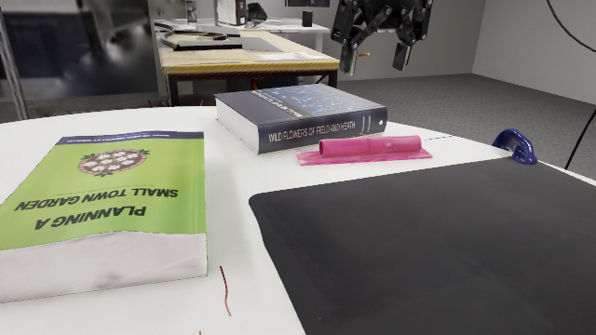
Nearer to camera: the blue clamp @ 522,154, or the green book @ 149,231?
The green book is closest.
What's the z-distance of the dark book @ 292,127 from the camera (mm)?
I'd say 583 millimeters.
camera to the surface at 483,172 distance pls
Give it in mm.
Roughly 536 millimeters from the viewpoint.
What's the camera's distance to the surface at 563,235 (mm)?
That's 398 millimeters.
Looking at this photo, what's the depth of the surface at 492,295 (mm)?
317 millimeters, roughly.
What depth does the camera see the surface at 360,150 at (mm)?
Estimated at 564 millimeters.
